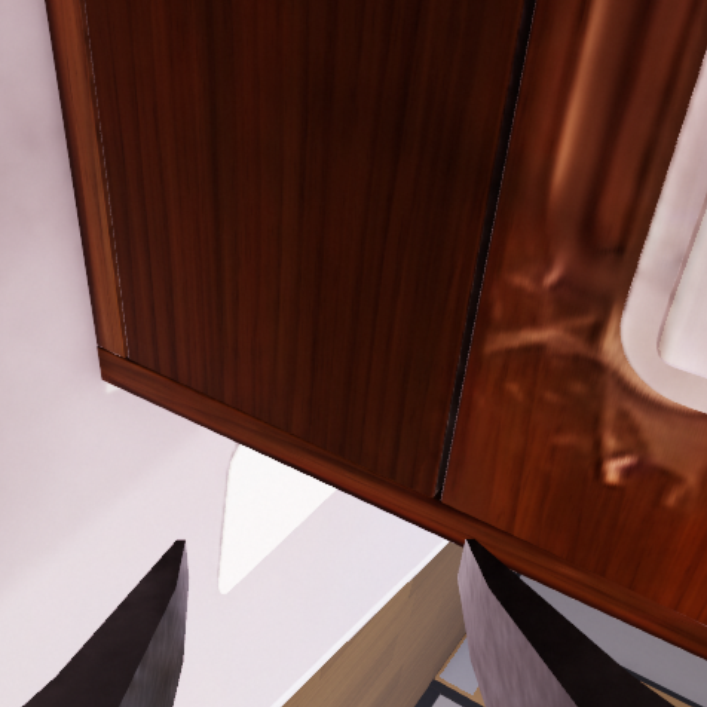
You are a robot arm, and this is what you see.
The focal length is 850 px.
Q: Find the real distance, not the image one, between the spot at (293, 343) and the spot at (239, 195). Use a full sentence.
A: The vector from the spot at (293, 343) to the spot at (239, 195) has a length of 39 mm.
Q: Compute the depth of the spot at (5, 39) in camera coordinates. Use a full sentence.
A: Relative to the camera, the spot at (5, 39) sits at a depth of 194 mm.
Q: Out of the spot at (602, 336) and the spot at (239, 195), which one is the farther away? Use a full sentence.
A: Given the spot at (602, 336) and the spot at (239, 195), the farther one from the lens is the spot at (239, 195).
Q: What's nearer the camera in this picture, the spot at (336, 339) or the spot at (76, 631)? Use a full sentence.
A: When the spot at (336, 339) and the spot at (76, 631) are compared by distance to the camera, the closer is the spot at (336, 339).
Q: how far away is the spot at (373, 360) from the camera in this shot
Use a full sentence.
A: Looking through the camera, the spot at (373, 360) is about 201 mm away.
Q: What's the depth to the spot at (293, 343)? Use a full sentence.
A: Along the camera's viewing axis, the spot at (293, 343) is 212 mm out.
